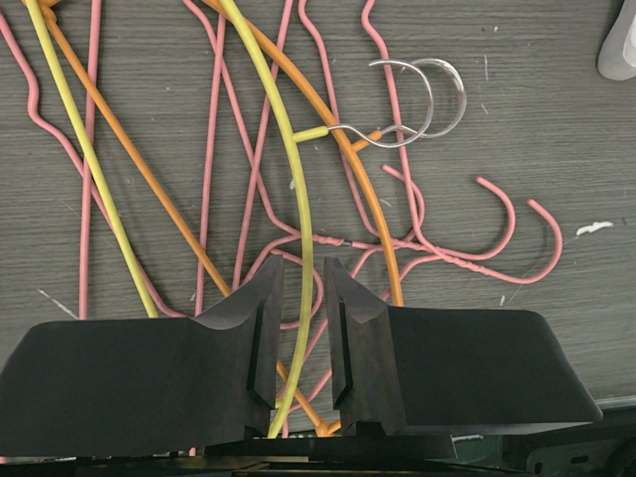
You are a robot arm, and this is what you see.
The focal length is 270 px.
Q: Work out how far the orange hanger seen at (x=49, y=18) is from the thin pink wire hanger seen at (x=83, y=259).
a: 93 millimeters
b: 136 millimeters
A: b
Q: At what distance from the camera does the thin pink wire hanger seen at (x=83, y=259) appear?
a: 358 millimeters
b: 168 millimeters
c: 79 millimeters
A: b
Q: Depth to the yellow hanger seen at (x=301, y=191), please.
a: 154 millimeters
b: 70 millimeters
A: a
Q: Which sits in front relative to the camera, the orange hanger seen at (x=49, y=18) or pixel (x=391, y=359)?
a: the orange hanger seen at (x=49, y=18)
b: pixel (x=391, y=359)
A: b
